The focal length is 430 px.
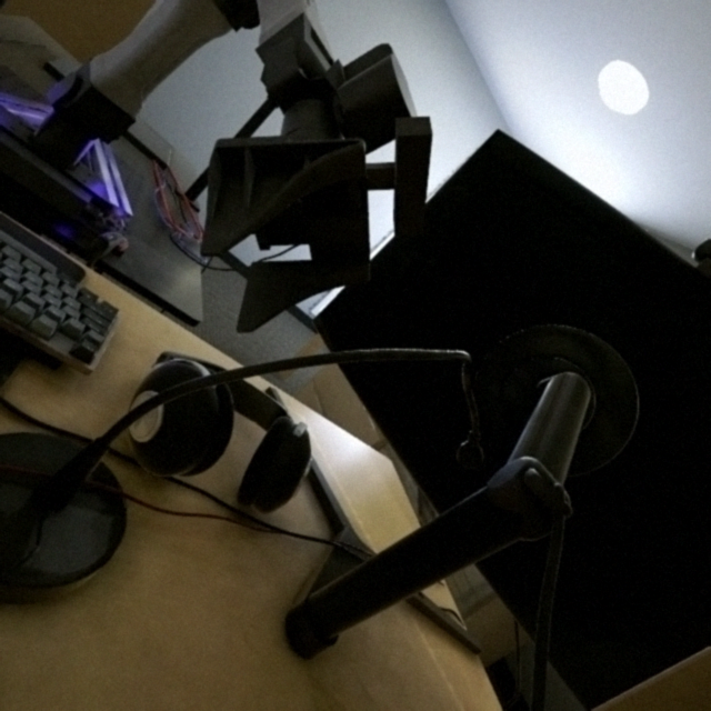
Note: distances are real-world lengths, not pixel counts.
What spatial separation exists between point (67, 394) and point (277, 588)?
0.27 meters

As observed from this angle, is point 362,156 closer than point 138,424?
Yes

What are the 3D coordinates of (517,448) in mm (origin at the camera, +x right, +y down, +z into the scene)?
(129, 74, 339)

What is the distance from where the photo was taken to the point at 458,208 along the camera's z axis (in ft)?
2.06

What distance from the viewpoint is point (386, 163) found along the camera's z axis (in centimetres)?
34.5

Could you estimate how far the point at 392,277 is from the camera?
664mm

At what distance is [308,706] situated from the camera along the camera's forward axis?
359mm

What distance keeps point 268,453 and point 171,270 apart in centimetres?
54.4

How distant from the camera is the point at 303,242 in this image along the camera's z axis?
364 millimetres

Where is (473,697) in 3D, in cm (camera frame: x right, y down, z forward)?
(15.5, 44.8, 55.8)

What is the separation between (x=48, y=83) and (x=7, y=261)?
92.9cm

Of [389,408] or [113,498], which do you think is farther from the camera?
[389,408]

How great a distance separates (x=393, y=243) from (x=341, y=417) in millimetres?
1588

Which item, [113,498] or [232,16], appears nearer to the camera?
[113,498]

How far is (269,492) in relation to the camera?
1.390ft

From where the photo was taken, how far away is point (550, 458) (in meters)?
0.32

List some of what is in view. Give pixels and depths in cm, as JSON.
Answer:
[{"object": "headphones", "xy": [178, 449], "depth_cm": 36.3}, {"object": "black desktop microphone", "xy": [79, 507], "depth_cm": 30.2}, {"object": "black cable", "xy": [553, 568], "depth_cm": 24.2}]

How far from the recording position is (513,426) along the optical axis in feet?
1.61
